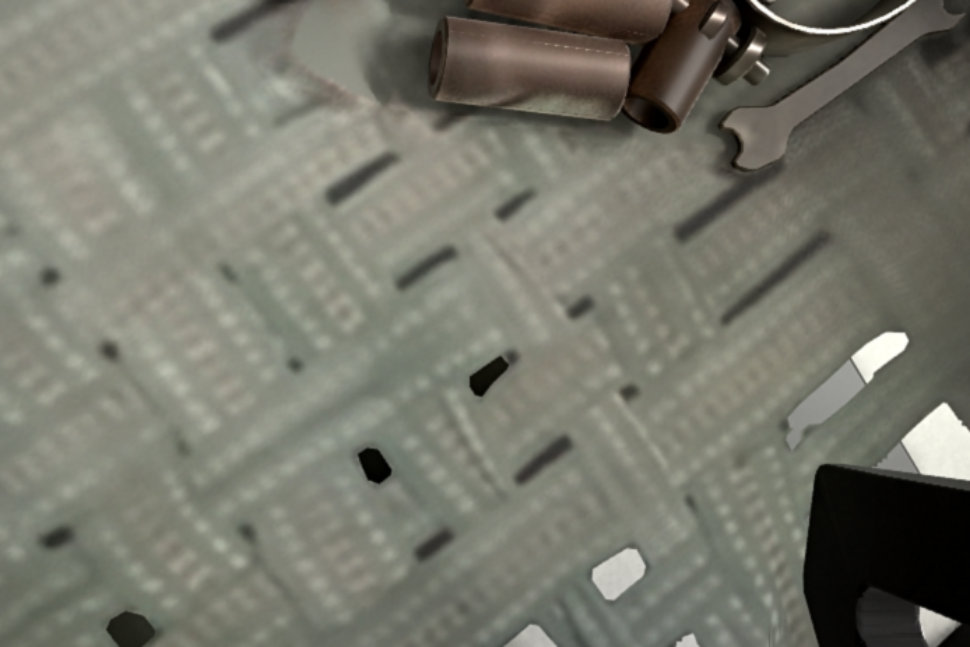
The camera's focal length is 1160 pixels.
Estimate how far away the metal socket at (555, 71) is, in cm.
38.9
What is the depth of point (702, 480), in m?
0.418
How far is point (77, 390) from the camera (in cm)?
36.4
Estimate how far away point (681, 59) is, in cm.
39.0
